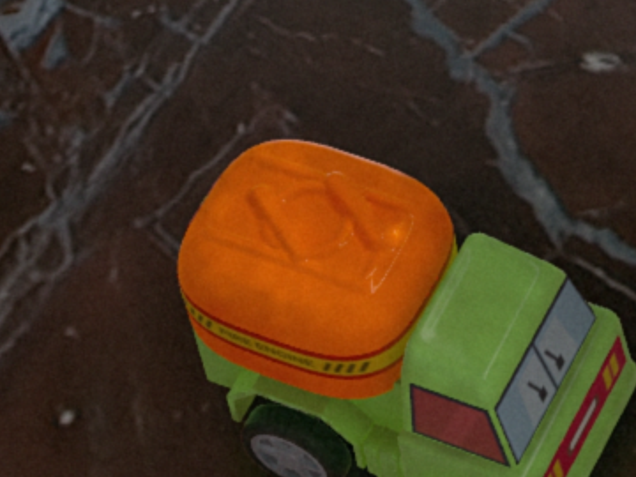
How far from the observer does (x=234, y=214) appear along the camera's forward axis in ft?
1.124

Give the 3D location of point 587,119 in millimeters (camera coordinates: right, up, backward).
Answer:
(35, 15, -390)

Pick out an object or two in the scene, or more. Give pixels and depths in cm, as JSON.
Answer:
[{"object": "green toy car", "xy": [371, 292], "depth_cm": 33.4}]

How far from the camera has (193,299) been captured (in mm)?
343

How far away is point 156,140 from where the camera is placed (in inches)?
15.65

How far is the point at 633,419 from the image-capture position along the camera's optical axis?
363 millimetres

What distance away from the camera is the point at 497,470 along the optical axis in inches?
13.37

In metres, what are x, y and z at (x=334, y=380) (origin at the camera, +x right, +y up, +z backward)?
(0.002, -0.016, -0.341)

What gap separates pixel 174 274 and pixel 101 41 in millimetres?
41

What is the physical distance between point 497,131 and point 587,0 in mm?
24

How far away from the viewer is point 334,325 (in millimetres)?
334

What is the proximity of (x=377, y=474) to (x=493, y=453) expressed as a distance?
2.1 centimetres

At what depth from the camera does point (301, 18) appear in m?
0.406

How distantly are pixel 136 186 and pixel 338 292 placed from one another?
0.066m

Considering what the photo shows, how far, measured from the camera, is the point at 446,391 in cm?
33.5
